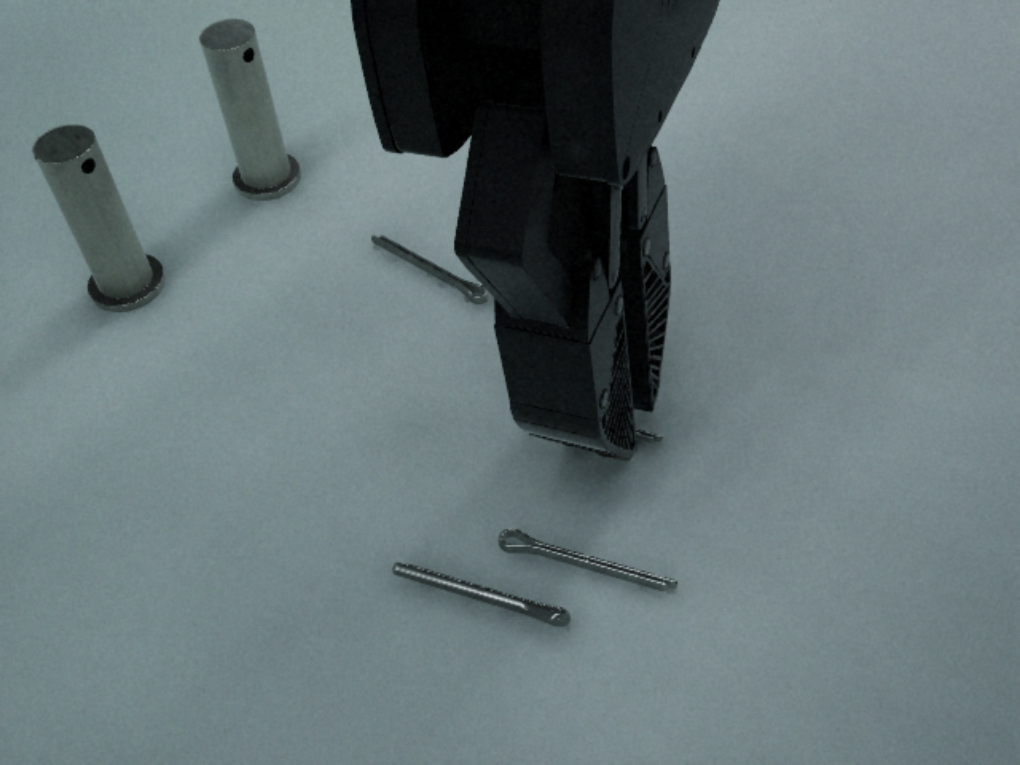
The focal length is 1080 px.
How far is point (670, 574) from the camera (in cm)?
30.9
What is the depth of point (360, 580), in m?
0.312
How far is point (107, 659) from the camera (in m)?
0.300
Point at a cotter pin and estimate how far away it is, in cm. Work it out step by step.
Position in the image: (469, 590)
Opposite edges: (392, 569), (570, 620)
Apparent span = sqrt((570 - 392)^2 + (620 - 569)^2) = 185 px
Real span: about 5.4 cm
Depth = focal length * real span / apparent span = 1080 * 5.4 / 185 = 31.5 cm
